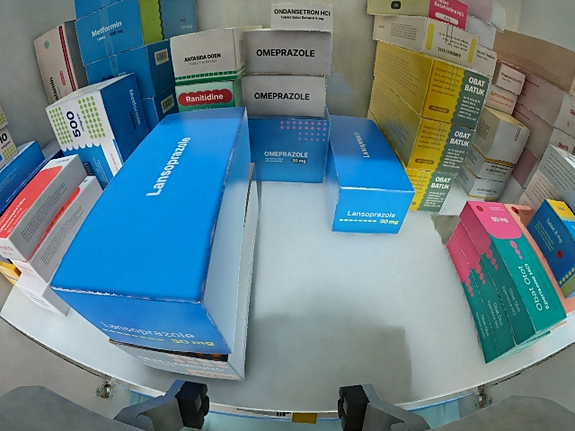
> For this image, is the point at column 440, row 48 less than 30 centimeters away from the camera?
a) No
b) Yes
b) Yes
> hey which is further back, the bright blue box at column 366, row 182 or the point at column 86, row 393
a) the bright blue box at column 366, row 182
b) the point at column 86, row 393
b) the point at column 86, row 393
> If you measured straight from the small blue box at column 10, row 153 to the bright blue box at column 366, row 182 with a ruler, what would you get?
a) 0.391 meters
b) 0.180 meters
a) 0.391 meters
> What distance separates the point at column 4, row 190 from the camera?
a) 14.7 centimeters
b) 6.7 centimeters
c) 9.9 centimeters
a) 14.7 centimeters
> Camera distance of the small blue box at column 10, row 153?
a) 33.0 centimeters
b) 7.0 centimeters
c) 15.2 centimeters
c) 15.2 centimeters
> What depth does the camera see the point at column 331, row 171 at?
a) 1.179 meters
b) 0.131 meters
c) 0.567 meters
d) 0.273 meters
d) 0.273 meters
